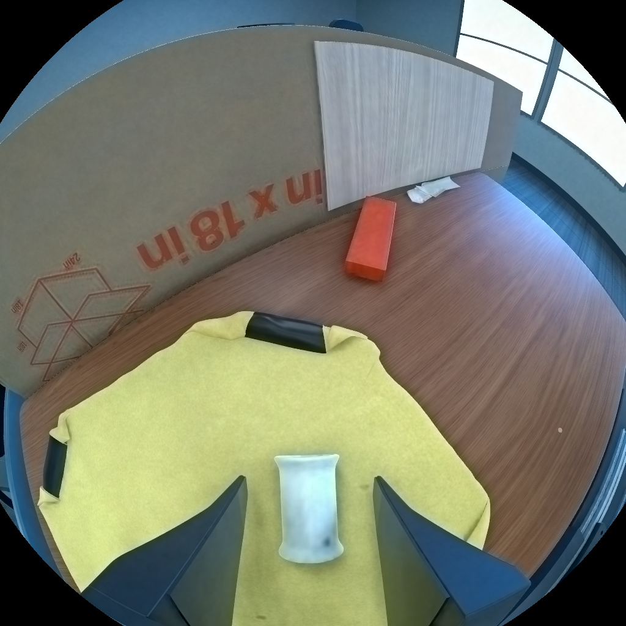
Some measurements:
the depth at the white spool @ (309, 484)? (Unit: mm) 86 mm or so.
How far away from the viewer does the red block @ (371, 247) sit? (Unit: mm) Close to 173 mm.
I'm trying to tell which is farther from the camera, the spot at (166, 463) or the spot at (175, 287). The spot at (175, 287) is farther.
